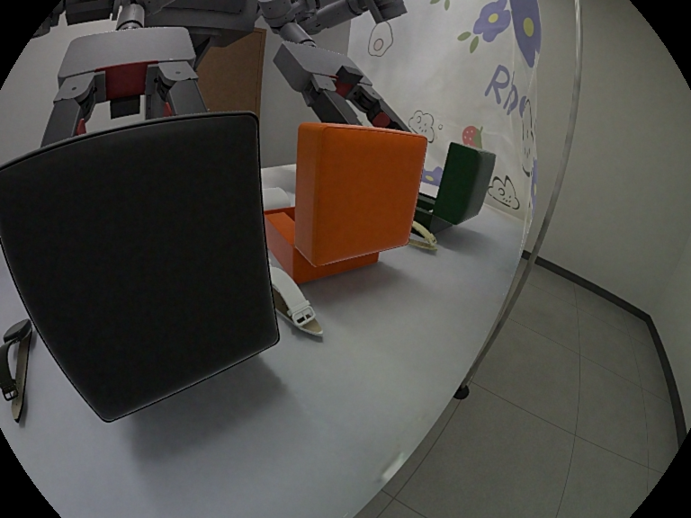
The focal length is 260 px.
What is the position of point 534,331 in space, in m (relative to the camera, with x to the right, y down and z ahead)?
(1.118, 0.428, 1.246)

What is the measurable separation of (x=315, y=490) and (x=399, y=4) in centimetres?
82.5

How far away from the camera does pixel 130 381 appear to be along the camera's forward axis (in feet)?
0.22

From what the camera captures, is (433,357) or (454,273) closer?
(433,357)

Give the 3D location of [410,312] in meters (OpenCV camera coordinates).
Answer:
(0.057, 0.046, 0.222)

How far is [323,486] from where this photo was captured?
0.10 m

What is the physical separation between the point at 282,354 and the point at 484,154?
31.9cm

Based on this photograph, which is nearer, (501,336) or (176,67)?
(176,67)

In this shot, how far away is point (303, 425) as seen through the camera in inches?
4.98

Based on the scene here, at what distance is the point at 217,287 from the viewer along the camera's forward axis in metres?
0.09

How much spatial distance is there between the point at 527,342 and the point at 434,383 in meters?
1.44

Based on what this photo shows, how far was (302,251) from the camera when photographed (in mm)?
207

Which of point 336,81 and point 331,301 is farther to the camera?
point 336,81

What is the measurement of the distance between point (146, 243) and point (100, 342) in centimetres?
3.8

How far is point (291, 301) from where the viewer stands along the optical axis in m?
0.18

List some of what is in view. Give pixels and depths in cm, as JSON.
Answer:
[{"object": "pale yellow-green wristwatch", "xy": [426, 234], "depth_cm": 32.2}, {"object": "white wristwatch", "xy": [300, 308], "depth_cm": 18.4}]

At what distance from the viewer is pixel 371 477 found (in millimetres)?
102

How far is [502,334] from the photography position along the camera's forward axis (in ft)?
4.01
